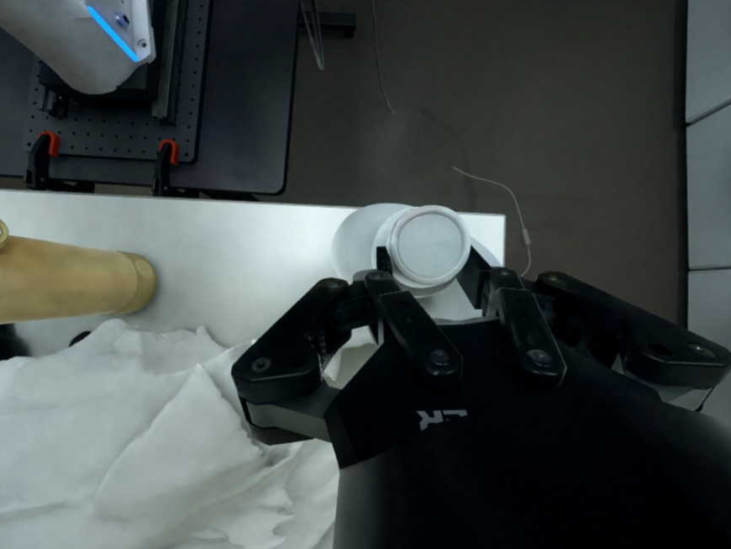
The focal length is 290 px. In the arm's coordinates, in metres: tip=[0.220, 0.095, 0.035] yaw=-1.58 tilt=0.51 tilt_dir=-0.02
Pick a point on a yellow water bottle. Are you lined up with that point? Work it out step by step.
Yellow water bottle: at (25, 291)
Going straight down, the gripper lands at: (419, 261)
Error right in the image ≈ -0.369 m
Error up in the image ≈ -0.010 m
Image right, in the arm's axes = (cos(yaw), sin(yaw)) = (cos(-1.58), sin(-1.58)) = (-0.009, -1.000)
Image up, in the arm's axes = (-sin(yaw), cos(yaw)) = (1.000, -0.009)
Move = error right × image right + error up × image up = -0.369 × (-0.009, -1.000) + (-0.010) × (1.000, -0.009) = (-0.007, 0.369) m
Goal = tip + move = (0.220, 0.095) + (-0.007, 0.369) = (0.213, 0.464) m
Distance to move = √((-0.007)² + 0.369²) = 0.369 m
Lined up (within 0.02 m)? 0.369 ≥ 0.02, so no
